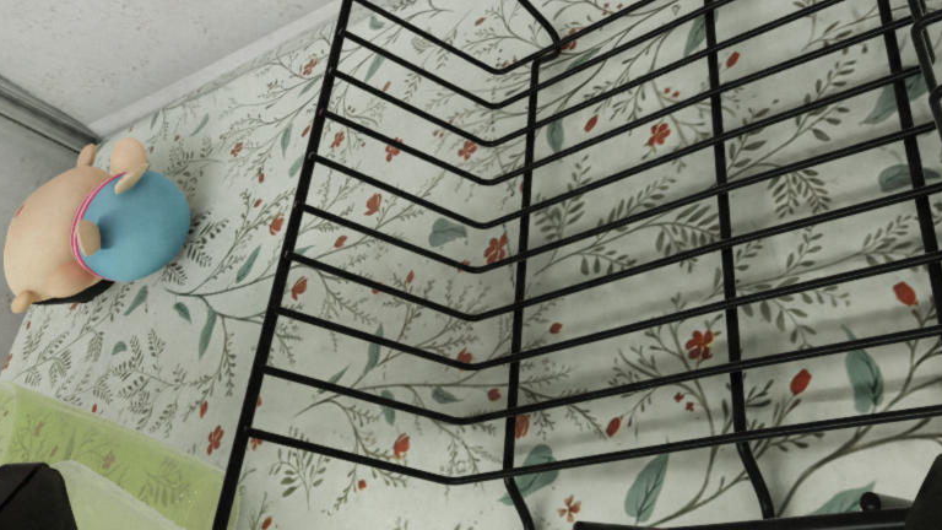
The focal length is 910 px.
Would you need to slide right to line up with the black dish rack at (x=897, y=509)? yes
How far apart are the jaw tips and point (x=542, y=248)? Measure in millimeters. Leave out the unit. 331
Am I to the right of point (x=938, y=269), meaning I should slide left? no
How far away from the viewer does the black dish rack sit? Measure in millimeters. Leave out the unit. 192
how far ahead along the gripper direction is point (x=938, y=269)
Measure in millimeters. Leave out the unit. 170
